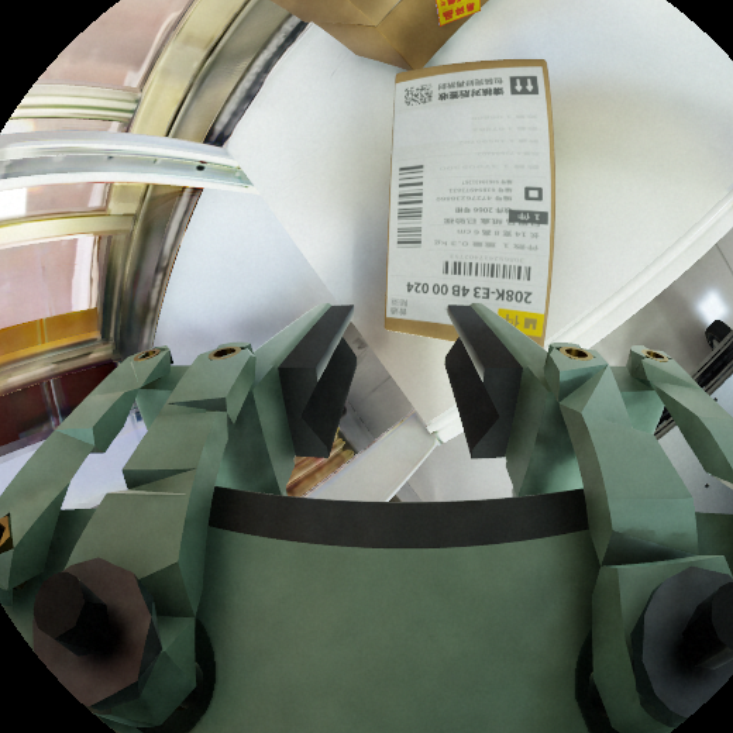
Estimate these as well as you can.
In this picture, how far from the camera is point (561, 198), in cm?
14.3 cm
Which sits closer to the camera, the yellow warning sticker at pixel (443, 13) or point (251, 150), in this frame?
the yellow warning sticker at pixel (443, 13)
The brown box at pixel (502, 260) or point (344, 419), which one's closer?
the brown box at pixel (502, 260)
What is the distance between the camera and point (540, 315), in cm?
11.6 cm
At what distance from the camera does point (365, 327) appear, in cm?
24.2 cm
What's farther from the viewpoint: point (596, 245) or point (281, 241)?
point (281, 241)
